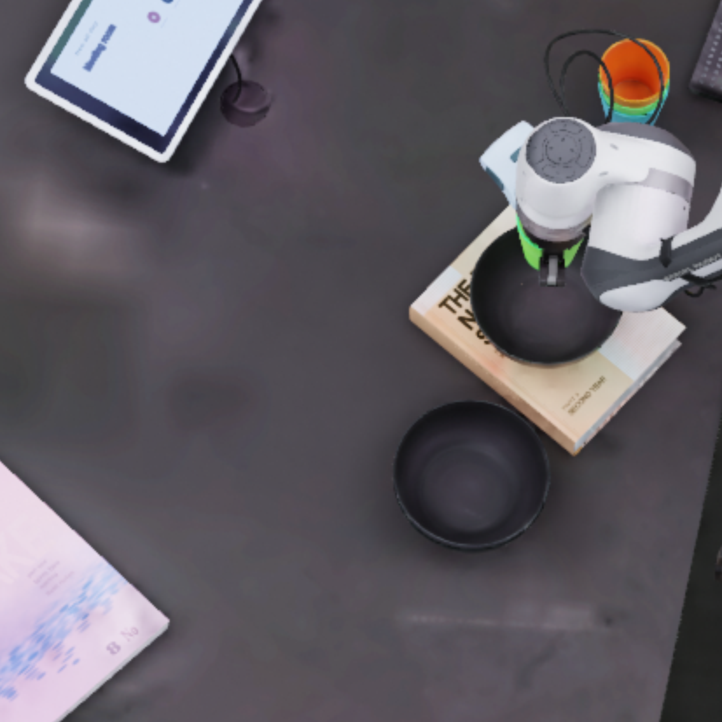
the point at 149,619 range from camera: 4.55 metres.
the black bowl at 474,476 range from camera: 4.61 metres.
the point at 18,569 range from camera: 4.57 metres.
the point at 341,32 range from camera: 4.83 metres.
the white-framed tablet at 124,81 range from camera: 4.77 metres.
the point at 499,450 range from camera: 4.61 metres.
